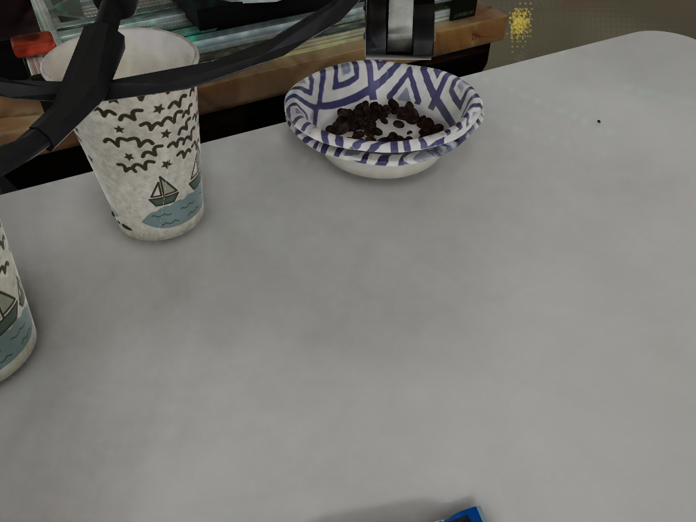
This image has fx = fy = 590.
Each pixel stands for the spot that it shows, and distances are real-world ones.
Let me check the distance from the spot at pixel 163,475 to the spot at pixel 151,192. Tell me briefly.
=> About 171 mm, straight-line.
Compute the depth of the spot at pixel 151,192 in camera coordinates. Tell me briefly.
=> I'd say 361 mm.
Measure how far the spot at pixel 144,49 and the spot at pixel 340,459 are from each other. Tell me briefly.
=> Close to 277 mm.
distance from camera to the spot at pixel 53,359? Tell me briefly.
=> The spot at pixel 53,359 sits about 321 mm away.
Figure out whether the spot at pixel 144,49 or the spot at pixel 409,440 is nearer the camera. Tell me briefly.
=> The spot at pixel 409,440 is closer to the camera.
What's the camera depth reading for the spot at pixel 163,475? Tell me briefly.
=> 273 mm, roughly.
